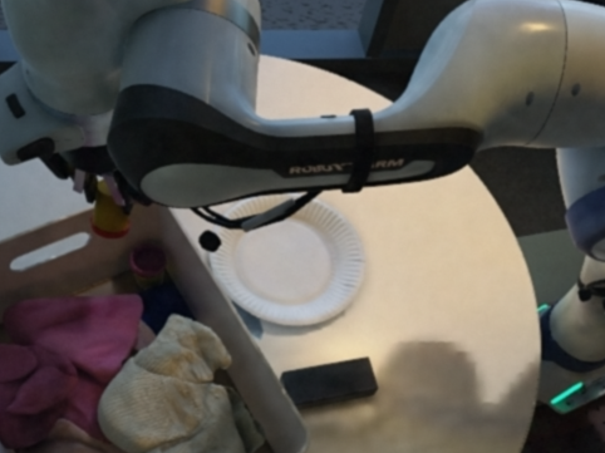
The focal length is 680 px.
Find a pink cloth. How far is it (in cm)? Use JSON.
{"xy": [49, 369], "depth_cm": 74.5}
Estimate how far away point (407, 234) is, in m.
1.060
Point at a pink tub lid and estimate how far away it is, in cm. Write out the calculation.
Position in the image: (142, 255)
Endpoints: (129, 261), (166, 261)
Apparent size = 166 - 129 = 37 px
Actual size ≈ 4.8 cm
Depth = focal length * actual size / apparent size = 680 * 4.8 / 37 = 88.2 cm
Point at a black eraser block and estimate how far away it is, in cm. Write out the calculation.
Position in the image: (342, 378)
Endpoints: (325, 363), (332, 402)
Apparent size = sqrt((332 - 325)^2 + (402 - 363)^2) = 40 px
Actual size ≈ 5.3 cm
Depth = focal length * actual size / apparent size = 680 * 5.3 / 40 = 90.1 cm
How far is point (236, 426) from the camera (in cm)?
78.3
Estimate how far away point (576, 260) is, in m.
1.355
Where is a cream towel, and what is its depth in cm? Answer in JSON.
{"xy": [188, 429], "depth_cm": 76.9}
